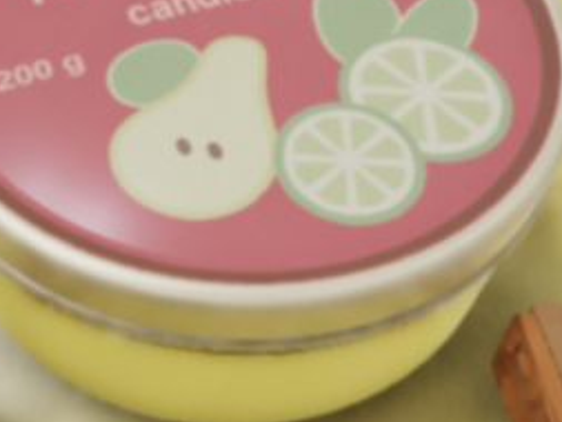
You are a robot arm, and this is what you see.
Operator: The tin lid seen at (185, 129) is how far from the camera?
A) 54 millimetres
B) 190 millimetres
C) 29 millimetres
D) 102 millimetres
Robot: D
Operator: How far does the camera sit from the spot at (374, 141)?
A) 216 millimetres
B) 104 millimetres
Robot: B
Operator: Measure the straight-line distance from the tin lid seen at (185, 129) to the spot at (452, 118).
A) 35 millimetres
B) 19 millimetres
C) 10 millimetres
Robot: A
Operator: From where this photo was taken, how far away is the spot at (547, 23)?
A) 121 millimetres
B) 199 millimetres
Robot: A
